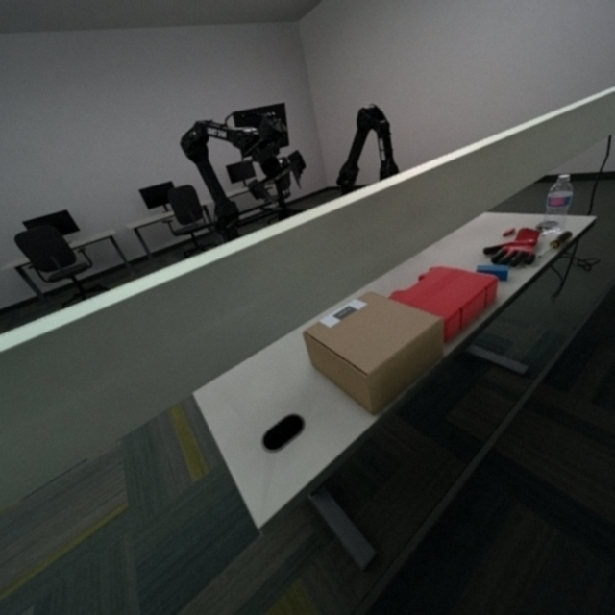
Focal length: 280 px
Which is closer to the camera if you compare the clear water bottle at pixel (555, 226) and the spot at pixel (589, 105)?
the spot at pixel (589, 105)
Which is closer to the camera if you compare the spot at pixel (176, 471) and the brown cardboard box at pixel (342, 344)?
the brown cardboard box at pixel (342, 344)
Which is closer to the camera if you compare the spot at pixel (188, 337) and the spot at pixel (552, 149)?
the spot at pixel (188, 337)
Which is closer to the camera if you compare the spot at pixel (556, 157) and the spot at pixel (366, 281)?
the spot at pixel (366, 281)
